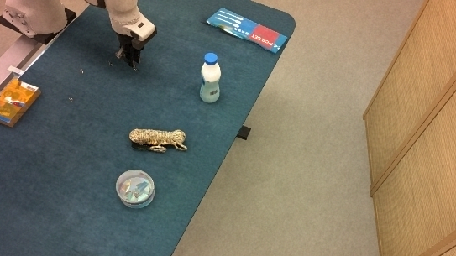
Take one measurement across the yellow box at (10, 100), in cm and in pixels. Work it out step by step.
Actual size: about 9.8 cm
Endpoints: (1, 92), (25, 112)
Apparent size = sqrt((25 - 1)^2 + (112 - 92)^2) = 31 px
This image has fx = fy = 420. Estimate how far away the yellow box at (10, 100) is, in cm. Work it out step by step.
Distance from the camera = focal length * actual size / apparent size = 420 * 9.8 / 31 = 132.8 cm
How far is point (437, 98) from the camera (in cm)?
154.2
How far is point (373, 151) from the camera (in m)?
2.197
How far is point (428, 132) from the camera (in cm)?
159.7
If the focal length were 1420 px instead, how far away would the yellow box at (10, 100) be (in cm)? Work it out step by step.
Distance from the camera = focal length * actual size / apparent size = 1420 * 9.8 / 31 = 448.9 cm
